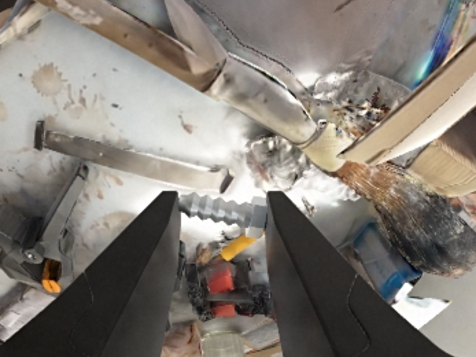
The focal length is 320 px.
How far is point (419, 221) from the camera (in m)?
0.222
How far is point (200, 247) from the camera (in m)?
0.283
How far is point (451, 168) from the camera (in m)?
0.196
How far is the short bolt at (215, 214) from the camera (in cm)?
8.0
